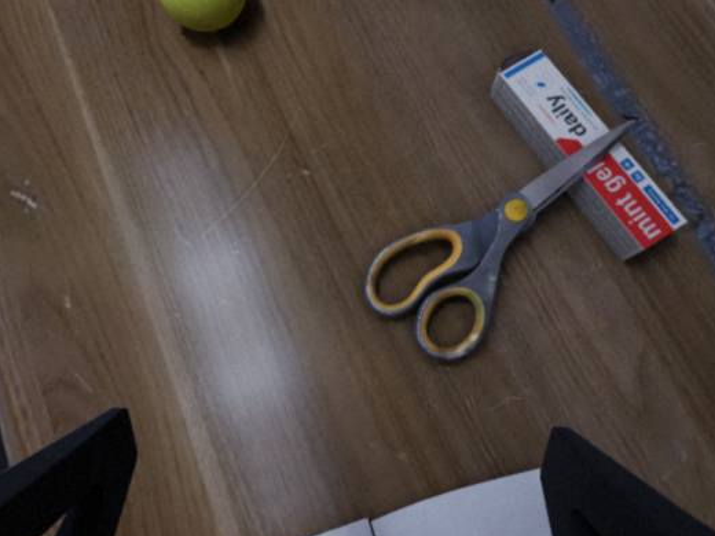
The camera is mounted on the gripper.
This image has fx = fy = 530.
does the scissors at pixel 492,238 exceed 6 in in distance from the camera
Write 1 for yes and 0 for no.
1
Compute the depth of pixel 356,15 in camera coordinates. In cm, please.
40.4 cm.
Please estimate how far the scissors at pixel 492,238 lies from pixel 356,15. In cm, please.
20.2 cm.
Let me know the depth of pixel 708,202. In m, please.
0.371 m.
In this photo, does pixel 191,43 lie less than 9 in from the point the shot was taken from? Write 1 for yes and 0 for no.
0
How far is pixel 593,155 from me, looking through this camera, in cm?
34.3 cm.
